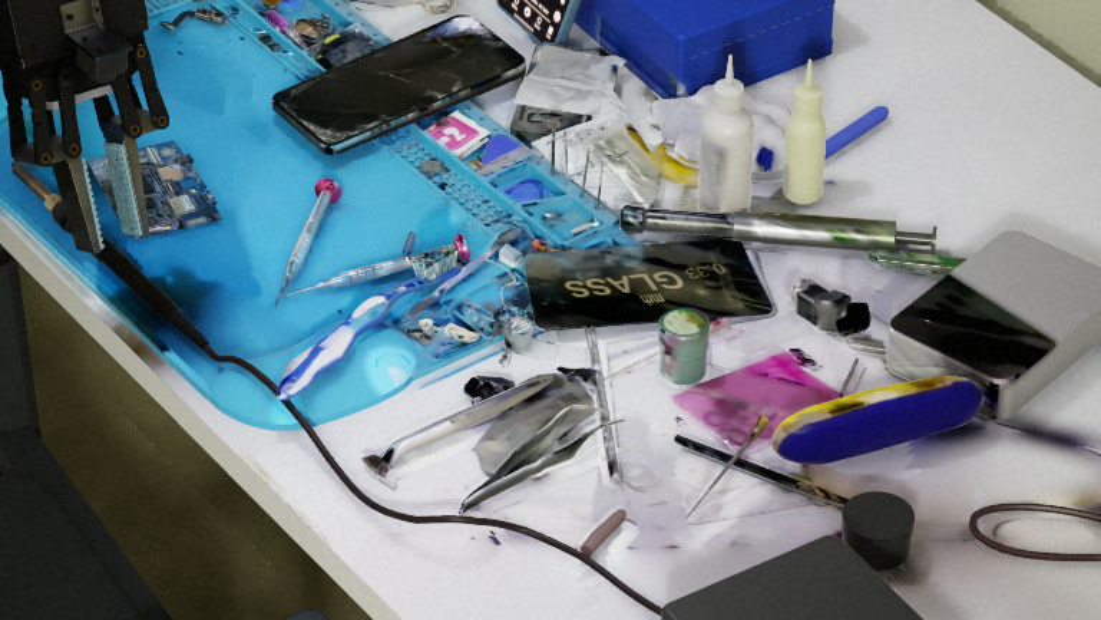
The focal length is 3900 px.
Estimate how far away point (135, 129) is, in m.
2.429
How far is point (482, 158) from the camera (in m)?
2.553
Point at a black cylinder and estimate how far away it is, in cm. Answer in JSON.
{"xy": [869, 521], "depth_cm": 224.7}
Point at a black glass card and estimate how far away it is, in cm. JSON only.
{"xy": [635, 273], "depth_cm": 245.5}
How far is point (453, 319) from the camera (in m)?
2.430
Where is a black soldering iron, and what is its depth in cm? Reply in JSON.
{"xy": [122, 263], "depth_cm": 244.8}
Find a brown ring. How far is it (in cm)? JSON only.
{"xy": [1073, 513], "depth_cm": 228.8}
